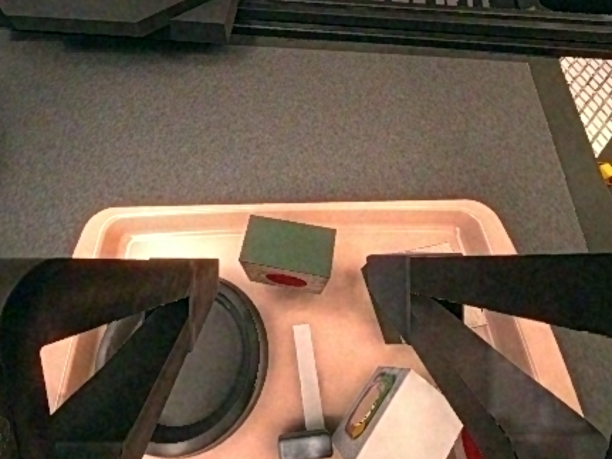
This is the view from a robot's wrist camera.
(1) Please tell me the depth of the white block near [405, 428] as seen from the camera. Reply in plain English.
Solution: I'd say 99 millimeters.
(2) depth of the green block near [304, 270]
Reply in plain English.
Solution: The green block near [304, 270] sits about 113 millimeters away.
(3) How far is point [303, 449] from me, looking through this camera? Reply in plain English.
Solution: Somewhere near 115 millimeters.
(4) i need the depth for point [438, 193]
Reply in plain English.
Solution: Depth: 180 millimeters.
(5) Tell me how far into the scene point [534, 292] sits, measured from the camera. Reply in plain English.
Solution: Roughly 50 millimeters from the viewpoint.
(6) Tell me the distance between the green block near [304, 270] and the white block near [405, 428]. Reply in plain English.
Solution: My estimate is 58 millimeters.
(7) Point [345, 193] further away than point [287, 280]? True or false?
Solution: True
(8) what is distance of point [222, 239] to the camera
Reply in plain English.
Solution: 154 millimeters or so.
